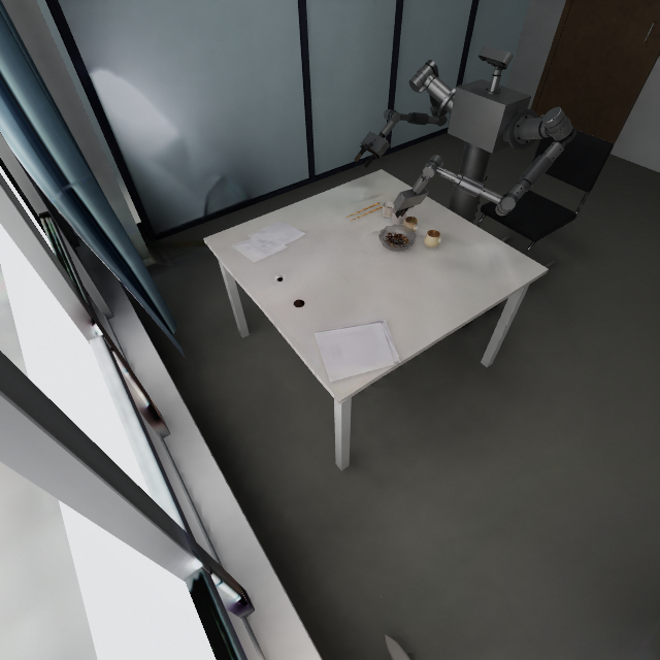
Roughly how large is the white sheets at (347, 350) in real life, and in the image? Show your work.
Actual size ≈ 27.5 cm
Edges: (322, 357), (388, 339)
Size in pixels = √((388 - 322)² + (357 - 339)²) = 68 px
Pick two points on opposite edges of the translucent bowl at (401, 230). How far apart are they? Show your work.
Actual size ≈ 18.0 cm
Edges: (378, 238), (415, 238)
Size in pixels = 415 - 378 = 37 px
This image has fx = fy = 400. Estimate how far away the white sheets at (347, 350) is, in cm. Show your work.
Depth = focal length × actual size / size in pixels = 400 × 27.5 / 68 = 161.8 cm
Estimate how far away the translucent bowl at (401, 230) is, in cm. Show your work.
Depth = focal length × actual size / size in pixels = 400 × 18.0 / 37 = 194.6 cm
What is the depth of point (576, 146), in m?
2.493
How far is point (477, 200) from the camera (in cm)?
224.4
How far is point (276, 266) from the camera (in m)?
1.926
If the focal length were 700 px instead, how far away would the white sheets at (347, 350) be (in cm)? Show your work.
Depth = focal length × actual size / size in pixels = 700 × 27.5 / 68 = 283.1 cm
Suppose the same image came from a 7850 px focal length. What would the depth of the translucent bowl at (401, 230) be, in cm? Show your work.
Depth = focal length × actual size / size in pixels = 7850 × 18.0 / 37 = 3818.9 cm
